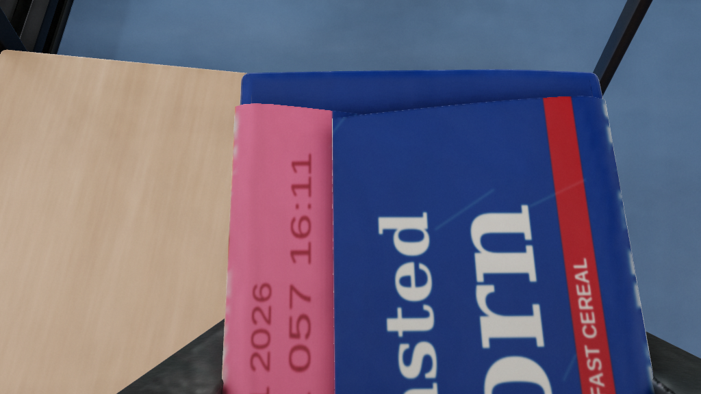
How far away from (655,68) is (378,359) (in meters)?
0.28

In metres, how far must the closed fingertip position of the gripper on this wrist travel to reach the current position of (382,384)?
0.03

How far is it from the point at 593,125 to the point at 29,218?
0.664 ft

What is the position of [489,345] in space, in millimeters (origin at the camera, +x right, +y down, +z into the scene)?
(14, 15, 84)

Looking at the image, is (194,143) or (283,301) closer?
(283,301)

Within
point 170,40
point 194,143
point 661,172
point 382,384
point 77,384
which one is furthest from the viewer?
point 170,40

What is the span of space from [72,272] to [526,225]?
0.19 meters

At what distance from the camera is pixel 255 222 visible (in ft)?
0.30

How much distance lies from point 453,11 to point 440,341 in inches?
10.80

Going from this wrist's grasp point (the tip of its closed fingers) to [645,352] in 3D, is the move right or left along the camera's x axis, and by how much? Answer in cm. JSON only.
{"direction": "right", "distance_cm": 2.2}

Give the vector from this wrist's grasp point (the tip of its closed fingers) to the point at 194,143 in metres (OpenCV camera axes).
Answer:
(-0.059, -0.037, 0.152)

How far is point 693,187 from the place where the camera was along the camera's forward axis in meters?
0.31

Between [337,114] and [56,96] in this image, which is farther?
[56,96]

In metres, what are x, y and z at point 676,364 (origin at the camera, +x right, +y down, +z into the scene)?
(0.035, 0.018, 0.088)

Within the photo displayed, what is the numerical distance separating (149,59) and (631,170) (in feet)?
0.63

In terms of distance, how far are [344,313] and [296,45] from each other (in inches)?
10.24

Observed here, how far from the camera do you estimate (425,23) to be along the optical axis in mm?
338

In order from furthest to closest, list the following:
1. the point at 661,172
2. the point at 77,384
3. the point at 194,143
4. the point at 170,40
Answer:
the point at 170,40
the point at 661,172
the point at 194,143
the point at 77,384

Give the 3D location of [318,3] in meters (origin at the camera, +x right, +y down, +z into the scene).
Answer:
(-0.013, -0.080, 0.343)

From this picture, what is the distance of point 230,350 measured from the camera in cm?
8.5

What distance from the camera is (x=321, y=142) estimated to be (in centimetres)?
9.5

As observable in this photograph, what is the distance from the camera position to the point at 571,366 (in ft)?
0.27

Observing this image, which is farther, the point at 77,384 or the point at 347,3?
the point at 347,3

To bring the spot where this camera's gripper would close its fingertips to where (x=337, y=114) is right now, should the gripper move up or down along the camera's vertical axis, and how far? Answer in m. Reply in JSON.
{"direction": "up", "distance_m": 0.030}

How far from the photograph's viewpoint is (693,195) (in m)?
0.31

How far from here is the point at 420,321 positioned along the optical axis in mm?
85

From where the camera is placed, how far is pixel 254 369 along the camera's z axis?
3.30 inches
